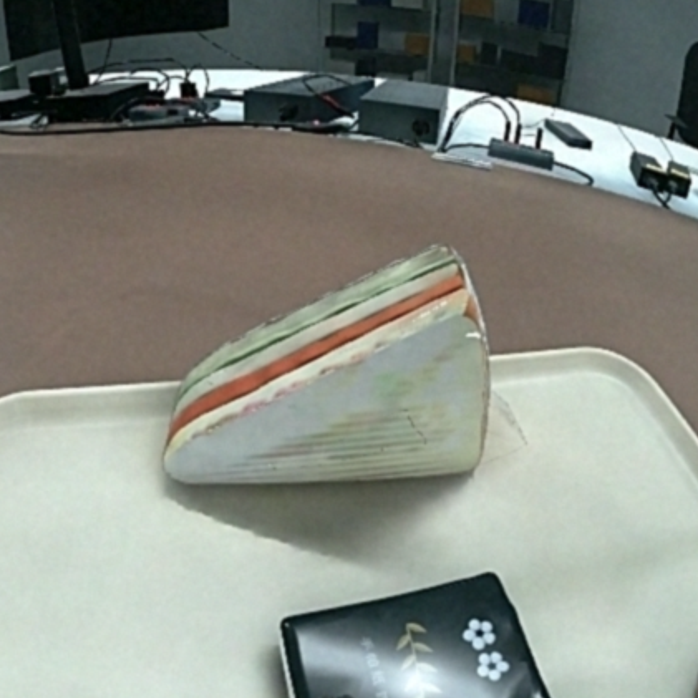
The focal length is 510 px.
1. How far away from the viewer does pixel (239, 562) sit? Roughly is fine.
18 centimetres.
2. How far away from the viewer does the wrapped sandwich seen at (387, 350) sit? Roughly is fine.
15 centimetres.
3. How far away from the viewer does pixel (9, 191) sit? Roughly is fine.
48 centimetres.
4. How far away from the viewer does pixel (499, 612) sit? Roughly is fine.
15 centimetres.
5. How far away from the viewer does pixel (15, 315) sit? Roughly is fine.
29 centimetres.
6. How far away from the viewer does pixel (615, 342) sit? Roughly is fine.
32 centimetres.
